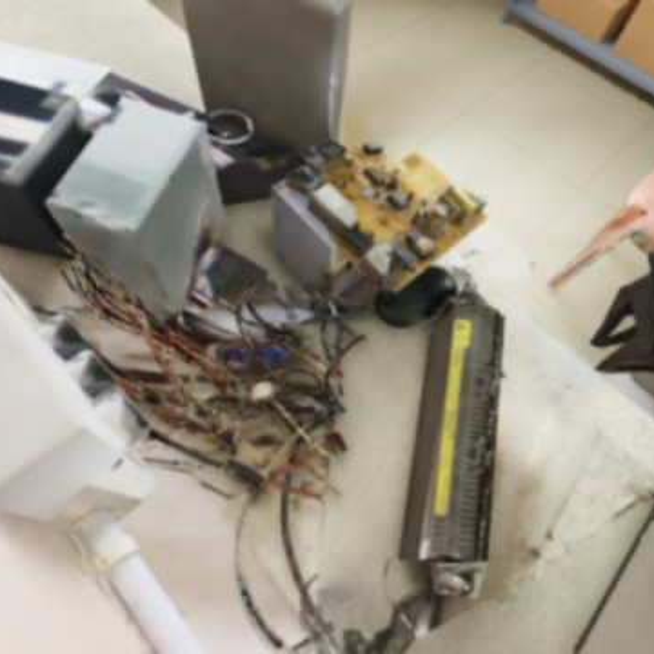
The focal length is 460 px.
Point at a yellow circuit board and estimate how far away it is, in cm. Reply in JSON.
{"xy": [409, 198], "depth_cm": 50.8}
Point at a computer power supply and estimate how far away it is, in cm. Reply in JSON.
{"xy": [131, 169], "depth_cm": 41.2}
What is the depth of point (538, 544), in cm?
43.7
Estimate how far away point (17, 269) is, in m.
0.529
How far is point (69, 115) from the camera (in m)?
0.476
